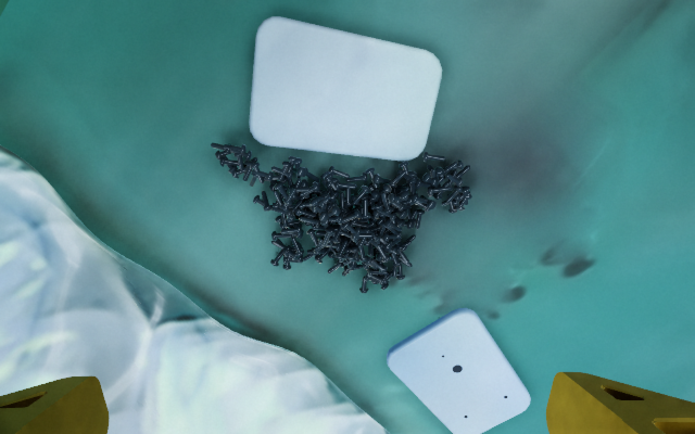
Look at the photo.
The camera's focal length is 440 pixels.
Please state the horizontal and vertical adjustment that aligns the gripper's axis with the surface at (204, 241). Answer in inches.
left: 2.2 inches, down: 0.8 inches
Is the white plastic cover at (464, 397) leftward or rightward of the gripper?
right
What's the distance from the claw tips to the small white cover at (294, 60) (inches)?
4.5 inches
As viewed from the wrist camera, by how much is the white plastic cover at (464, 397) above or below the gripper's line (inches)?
down: 4.1 inches
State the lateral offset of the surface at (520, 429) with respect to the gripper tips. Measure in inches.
right: 3.8 inches
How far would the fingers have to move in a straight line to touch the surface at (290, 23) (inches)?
4.8 inches
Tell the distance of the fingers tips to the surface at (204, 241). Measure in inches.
4.7 inches
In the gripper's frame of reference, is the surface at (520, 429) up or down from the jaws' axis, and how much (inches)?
down: 5.0 inches
